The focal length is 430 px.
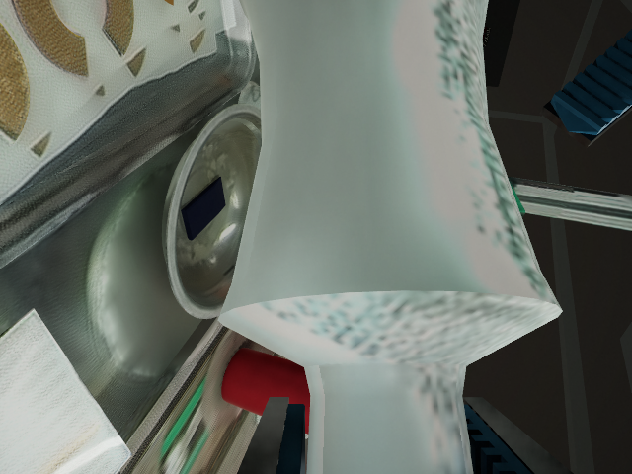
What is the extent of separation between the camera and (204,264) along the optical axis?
44.5 cm

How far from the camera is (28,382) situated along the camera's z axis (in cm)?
22.1

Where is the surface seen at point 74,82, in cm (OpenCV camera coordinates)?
(-14.8, -9.5, 26.1)

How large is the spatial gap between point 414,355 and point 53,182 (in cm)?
26.8

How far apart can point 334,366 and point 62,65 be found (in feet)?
0.875

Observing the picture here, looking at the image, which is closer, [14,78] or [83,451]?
[14,78]

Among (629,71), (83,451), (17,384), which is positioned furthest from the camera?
(83,451)

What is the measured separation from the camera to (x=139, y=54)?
1.000 ft

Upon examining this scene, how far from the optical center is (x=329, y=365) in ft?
0.208

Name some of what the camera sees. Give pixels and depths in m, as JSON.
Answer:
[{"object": "dark blue block", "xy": [207, 202], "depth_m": 0.419}, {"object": "metal tray", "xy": [150, 127], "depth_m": 0.318}, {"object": "golden-brown c-shaped ring", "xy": [40, 11], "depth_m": 0.230}]

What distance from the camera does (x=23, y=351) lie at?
21.3 centimetres

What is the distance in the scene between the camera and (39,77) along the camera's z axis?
0.786 ft

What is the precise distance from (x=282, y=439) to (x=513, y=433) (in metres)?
0.034

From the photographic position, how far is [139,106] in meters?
0.316

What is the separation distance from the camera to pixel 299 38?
73 millimetres

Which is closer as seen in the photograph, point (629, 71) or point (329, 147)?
point (329, 147)

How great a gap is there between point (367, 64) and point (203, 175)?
1.216ft

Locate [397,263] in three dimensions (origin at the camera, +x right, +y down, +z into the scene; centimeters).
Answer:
(1.0, 0.3, 5.1)
